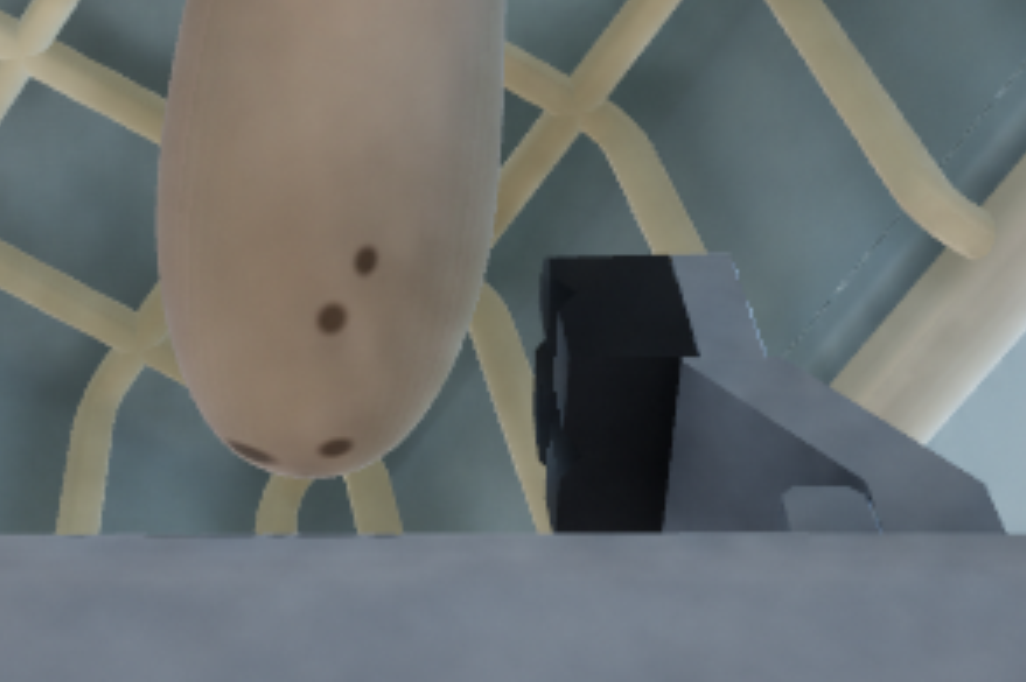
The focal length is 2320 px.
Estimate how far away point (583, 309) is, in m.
0.174
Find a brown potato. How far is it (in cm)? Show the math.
Pixel: (288, 134)
Opposite edges: (164, 109), (500, 127)
Span in pixels = √((500 − 164)² + (127 − 109)²) = 336 px
Physical span ≈ 3.3 cm
Distance = focal length × physical span ÷ span in pixels = 2320 × 3.3 ÷ 336 = 22.8 cm
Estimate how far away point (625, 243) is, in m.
0.250
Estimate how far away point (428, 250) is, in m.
0.226
